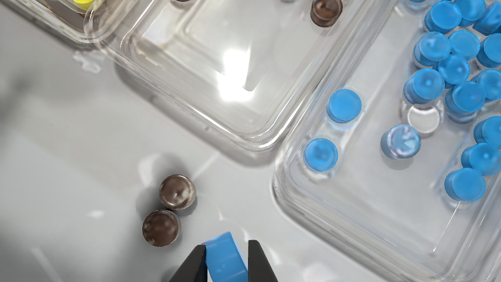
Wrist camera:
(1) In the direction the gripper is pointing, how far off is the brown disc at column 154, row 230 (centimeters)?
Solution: 6.4 centimetres forward.
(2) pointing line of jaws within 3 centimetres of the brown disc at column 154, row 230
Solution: No
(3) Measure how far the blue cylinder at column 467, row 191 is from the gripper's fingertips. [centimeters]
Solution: Around 15.2 centimetres, I'd say.
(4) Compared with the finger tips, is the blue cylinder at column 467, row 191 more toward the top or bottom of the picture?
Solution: The blue cylinder at column 467, row 191 is nearer the top of the picture than the finger tips.
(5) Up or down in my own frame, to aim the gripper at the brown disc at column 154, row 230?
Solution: Move down.
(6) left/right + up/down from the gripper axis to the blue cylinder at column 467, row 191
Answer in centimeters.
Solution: You'd move 12.8 centimetres right and 2.8 centimetres down.
